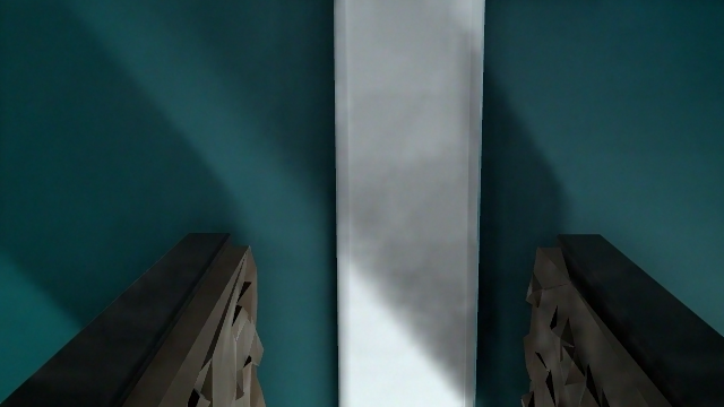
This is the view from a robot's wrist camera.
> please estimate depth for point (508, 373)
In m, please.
0.086 metres
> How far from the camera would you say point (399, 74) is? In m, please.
0.075 metres
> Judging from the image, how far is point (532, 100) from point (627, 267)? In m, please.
0.020 metres
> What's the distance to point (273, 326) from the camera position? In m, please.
0.085 metres
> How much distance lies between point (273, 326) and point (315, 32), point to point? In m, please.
0.030 metres
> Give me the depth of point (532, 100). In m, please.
0.080 metres
